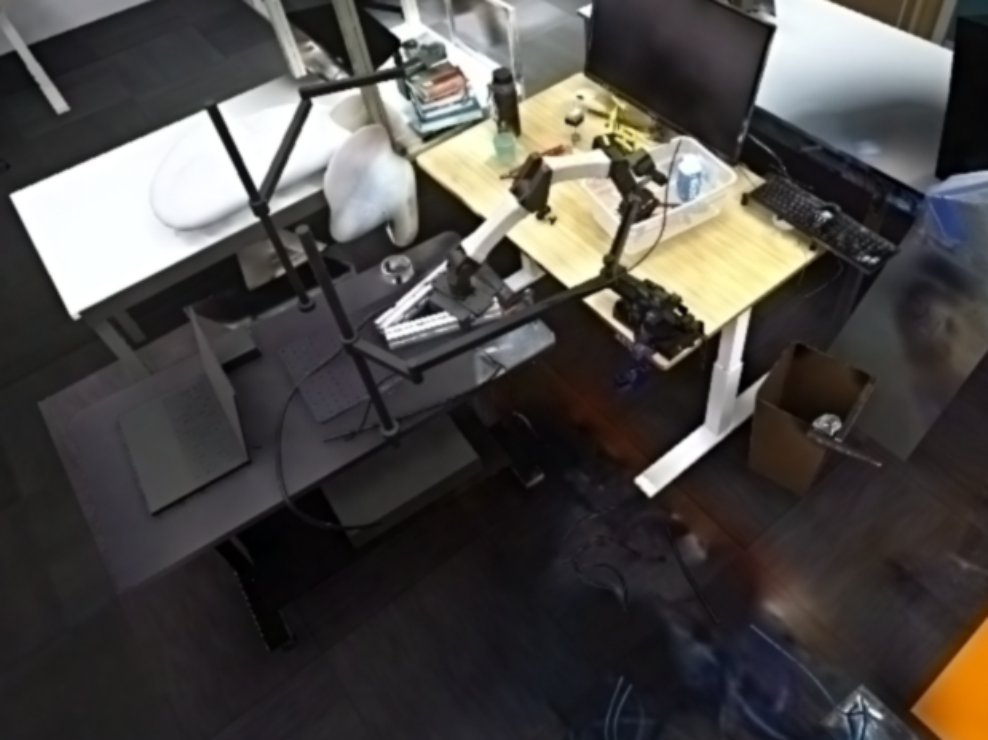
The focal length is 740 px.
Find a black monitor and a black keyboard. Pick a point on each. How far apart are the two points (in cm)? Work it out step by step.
Black monitor: at (645, 53), depth ~ 237.1 cm
Black keyboard: at (848, 236), depth ~ 205.8 cm
Offset across the image ~ 82.6 cm
Depth offset = 237.1 - 205.8 = 31.3 cm
Distance = sqrt(offset across the image**2 + depth offset**2) = sqrt(82.6**2 + 31.3**2) = 88.3 cm
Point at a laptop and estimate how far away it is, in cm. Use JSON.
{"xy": [198, 437], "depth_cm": 187.8}
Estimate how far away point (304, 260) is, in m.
2.733
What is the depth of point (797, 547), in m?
2.381
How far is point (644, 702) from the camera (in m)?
2.124
